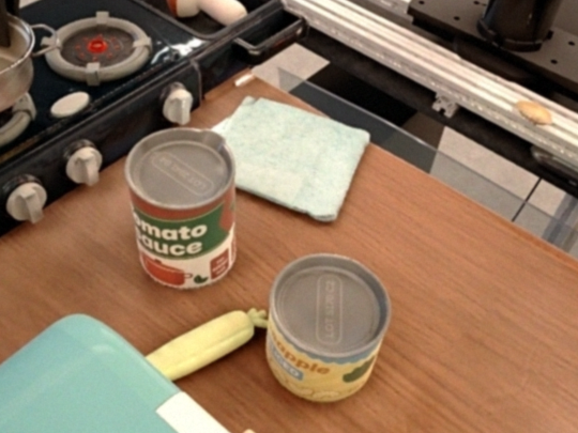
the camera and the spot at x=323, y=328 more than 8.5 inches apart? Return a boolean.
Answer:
True
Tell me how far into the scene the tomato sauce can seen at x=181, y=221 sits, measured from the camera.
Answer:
Approx. 14.3 inches
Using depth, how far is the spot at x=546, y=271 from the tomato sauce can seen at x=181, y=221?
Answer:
Approx. 10.1 inches
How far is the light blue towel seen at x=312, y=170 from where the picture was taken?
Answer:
Approx. 19.1 inches
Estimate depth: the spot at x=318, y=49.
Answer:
Approx. 26.3 inches
